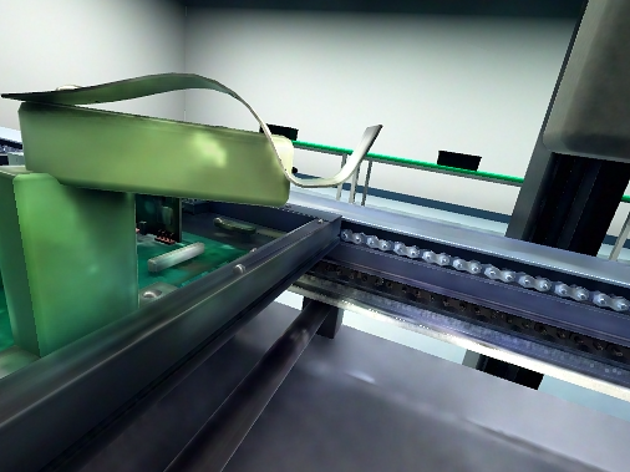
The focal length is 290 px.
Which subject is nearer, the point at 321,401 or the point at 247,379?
the point at 247,379

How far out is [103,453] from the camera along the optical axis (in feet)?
0.510

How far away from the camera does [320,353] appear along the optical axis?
238 mm

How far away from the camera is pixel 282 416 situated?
18.2 cm

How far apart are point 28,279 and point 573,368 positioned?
23.7 cm

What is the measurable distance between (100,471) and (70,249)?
147 mm

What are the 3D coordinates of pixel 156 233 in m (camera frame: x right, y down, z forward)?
(-0.080, -0.002, 0.153)

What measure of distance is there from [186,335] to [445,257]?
15.3cm

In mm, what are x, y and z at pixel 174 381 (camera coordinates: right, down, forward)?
(-35, 37, 78)

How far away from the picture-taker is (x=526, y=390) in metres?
0.221

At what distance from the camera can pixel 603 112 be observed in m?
0.261

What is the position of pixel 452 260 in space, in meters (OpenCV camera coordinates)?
(0.090, 0.016, 0.179)

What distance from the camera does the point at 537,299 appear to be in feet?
0.543

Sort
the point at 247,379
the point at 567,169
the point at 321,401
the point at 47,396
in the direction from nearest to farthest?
the point at 47,396
the point at 247,379
the point at 321,401
the point at 567,169

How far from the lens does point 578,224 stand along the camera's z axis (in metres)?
0.393

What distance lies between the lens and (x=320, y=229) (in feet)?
0.538

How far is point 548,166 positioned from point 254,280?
0.479 meters

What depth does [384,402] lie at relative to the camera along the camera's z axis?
198 millimetres

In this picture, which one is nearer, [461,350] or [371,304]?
[371,304]

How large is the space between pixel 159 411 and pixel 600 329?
26.1 cm

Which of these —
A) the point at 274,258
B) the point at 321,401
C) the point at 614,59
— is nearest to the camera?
the point at 274,258

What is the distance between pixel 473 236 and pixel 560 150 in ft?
0.764

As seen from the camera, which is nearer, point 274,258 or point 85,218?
point 85,218
